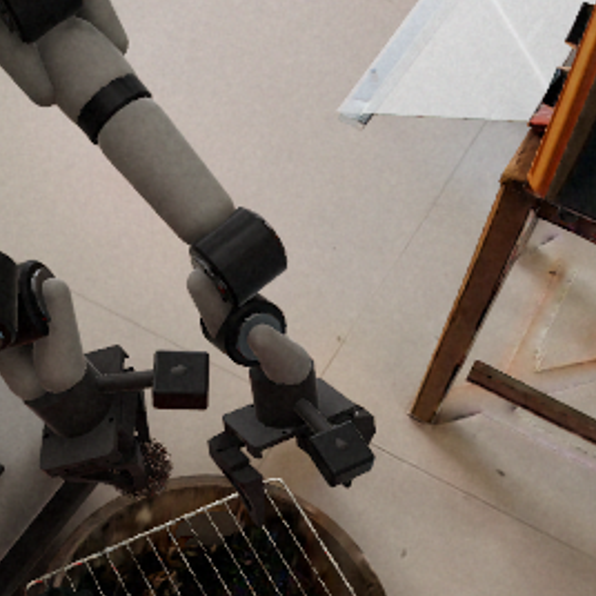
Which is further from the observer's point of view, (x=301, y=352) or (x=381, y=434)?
(x=381, y=434)

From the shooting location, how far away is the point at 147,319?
5.594ft

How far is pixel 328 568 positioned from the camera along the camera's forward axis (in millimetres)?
1429

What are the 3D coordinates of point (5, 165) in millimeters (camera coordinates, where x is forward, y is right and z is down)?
(1841, -416, -188)

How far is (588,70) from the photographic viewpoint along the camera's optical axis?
1.150m

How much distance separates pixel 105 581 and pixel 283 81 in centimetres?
91.2

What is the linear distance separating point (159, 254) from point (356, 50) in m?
0.541

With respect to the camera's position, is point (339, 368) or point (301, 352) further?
point (339, 368)

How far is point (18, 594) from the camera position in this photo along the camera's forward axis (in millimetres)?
1439

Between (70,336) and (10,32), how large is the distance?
10.72 inches

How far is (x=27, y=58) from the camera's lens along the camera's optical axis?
1051mm

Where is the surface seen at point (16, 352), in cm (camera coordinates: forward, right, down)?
(94.4, -20.6, 4.0)

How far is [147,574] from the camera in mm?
1423

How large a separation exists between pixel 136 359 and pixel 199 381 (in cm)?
71.7

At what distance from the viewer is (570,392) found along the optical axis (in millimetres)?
1722

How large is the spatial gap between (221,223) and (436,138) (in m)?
1.004

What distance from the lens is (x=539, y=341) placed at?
176.9 cm

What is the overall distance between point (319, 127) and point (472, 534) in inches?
27.51

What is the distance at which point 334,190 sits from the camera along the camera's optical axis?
6.219 ft

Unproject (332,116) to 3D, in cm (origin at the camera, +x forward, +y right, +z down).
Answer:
(199.1, 5.2, -27.4)
